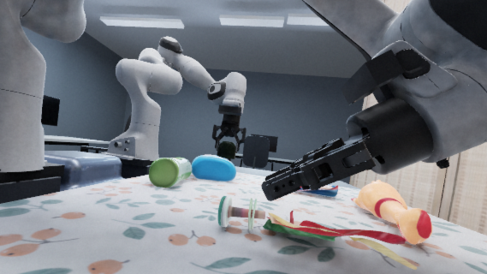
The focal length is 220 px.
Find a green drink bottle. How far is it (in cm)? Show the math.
Position in the image: (176, 171)
Endpoints: (170, 157), (170, 187)
Span in the image = 187 − 157 = 30 px
Physical span ≈ 6.3 cm
Depth = focal length × physical span / span in the image = 220 × 6.3 / 30 = 46.2 cm
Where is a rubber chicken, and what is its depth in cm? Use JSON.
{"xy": [390, 200], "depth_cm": 41.9}
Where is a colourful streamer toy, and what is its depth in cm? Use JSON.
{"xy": [278, 225], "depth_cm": 28.7}
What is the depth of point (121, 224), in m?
0.258
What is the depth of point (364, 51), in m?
0.349
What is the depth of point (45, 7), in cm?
42.2
